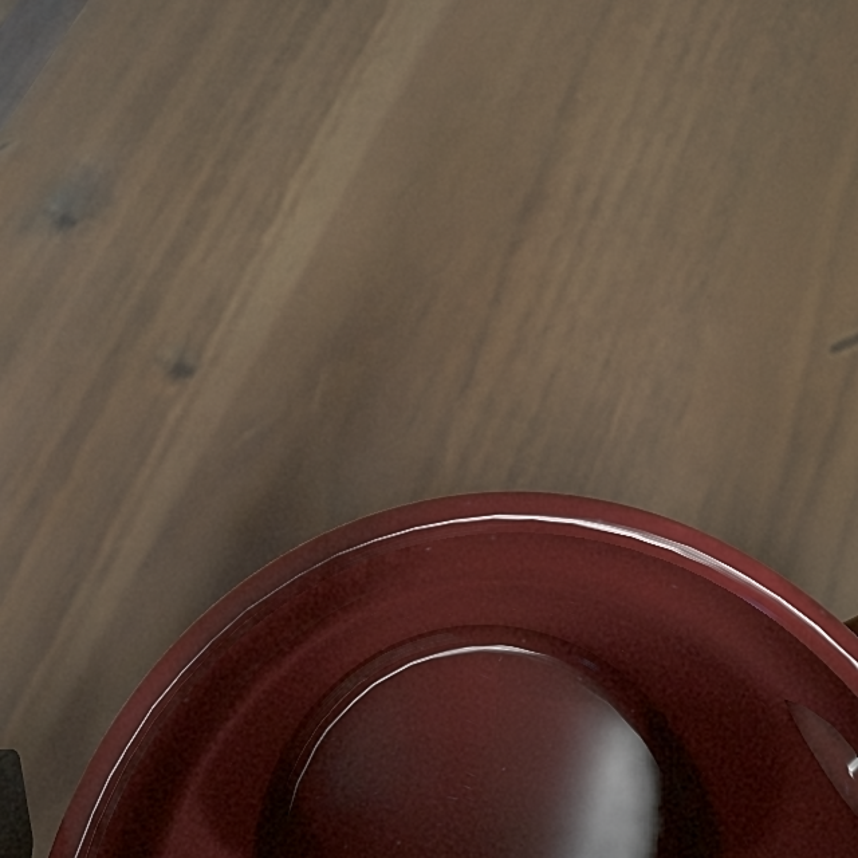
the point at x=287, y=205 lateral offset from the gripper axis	left by 35 millimetres
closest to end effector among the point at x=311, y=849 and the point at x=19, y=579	the point at x=311, y=849
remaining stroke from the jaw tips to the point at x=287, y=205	113 millimetres
